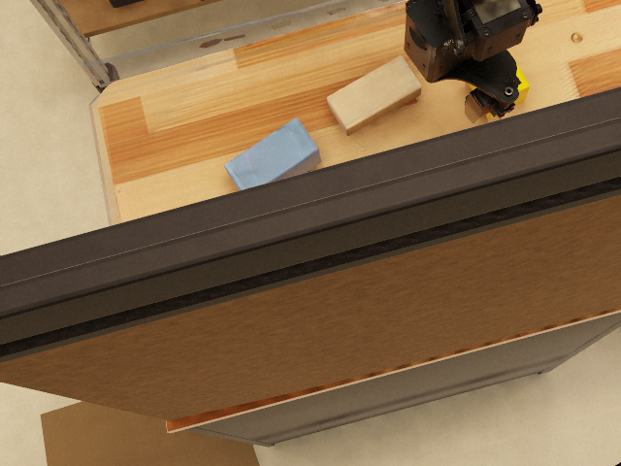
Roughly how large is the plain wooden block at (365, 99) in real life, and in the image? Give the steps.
True span: about 6.3 cm
Opposite edges: (335, 117), (413, 73)
Apparent span = sqrt((413 - 335)^2 + (117 - 73)^2) = 90 px
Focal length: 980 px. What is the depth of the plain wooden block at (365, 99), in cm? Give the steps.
Depth = focal length * true span / apparent span = 980 * 6.3 / 90 = 68.6 cm
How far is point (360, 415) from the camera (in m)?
1.049
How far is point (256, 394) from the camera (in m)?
0.619
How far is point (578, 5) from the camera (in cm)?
70.5
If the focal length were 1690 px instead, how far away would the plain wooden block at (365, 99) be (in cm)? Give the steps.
Depth = focal length * true span / apparent span = 1690 * 6.3 / 90 = 118.3 cm
